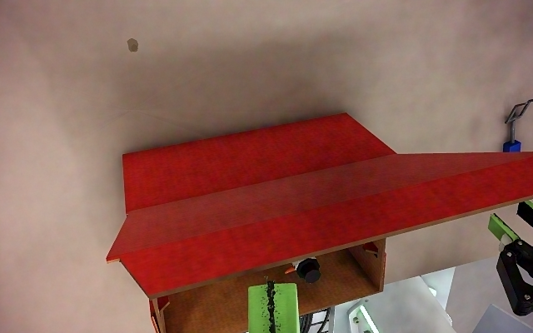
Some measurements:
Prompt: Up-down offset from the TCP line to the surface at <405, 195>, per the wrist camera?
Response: Up by 0.017 metres.

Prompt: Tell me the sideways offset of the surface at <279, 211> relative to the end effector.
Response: Right by 0.002 metres.

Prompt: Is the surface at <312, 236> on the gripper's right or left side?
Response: Right.

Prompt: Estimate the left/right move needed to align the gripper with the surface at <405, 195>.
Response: Right by 0.059 metres.

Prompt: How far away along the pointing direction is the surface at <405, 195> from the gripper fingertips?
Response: Around 0.060 metres.

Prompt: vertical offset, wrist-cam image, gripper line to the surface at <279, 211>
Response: Up by 0.008 metres.

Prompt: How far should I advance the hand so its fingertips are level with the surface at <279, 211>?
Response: Around 0.060 metres.

